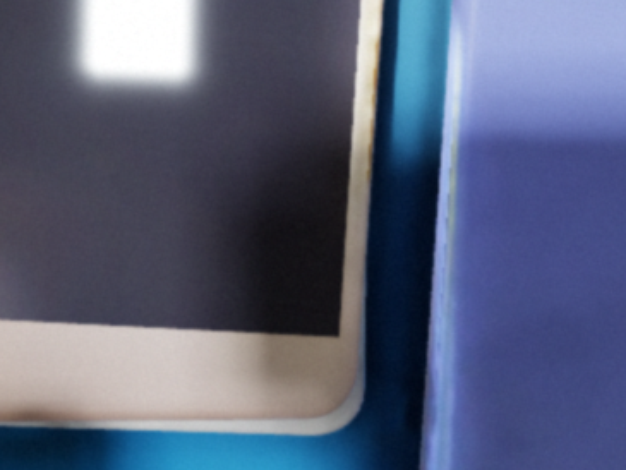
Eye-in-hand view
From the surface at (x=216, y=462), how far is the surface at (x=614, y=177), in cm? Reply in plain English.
The surface at (x=216, y=462) and the surface at (x=614, y=177) are 7.3 centimetres apart.
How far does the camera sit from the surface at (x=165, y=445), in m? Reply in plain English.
Seen from the camera, the surface at (x=165, y=445) lies at a depth of 0.166 metres.
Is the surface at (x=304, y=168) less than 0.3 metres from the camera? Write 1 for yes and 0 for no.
1
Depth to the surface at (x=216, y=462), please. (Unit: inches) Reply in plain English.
The surface at (x=216, y=462) lies at roughly 6.5 inches from the camera.
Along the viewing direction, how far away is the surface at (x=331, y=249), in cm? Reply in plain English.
The z-distance from the camera to the surface at (x=331, y=249) is 15.1 centimetres.
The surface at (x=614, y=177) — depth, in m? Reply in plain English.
The distance from the camera to the surface at (x=614, y=177) is 0.147 metres.
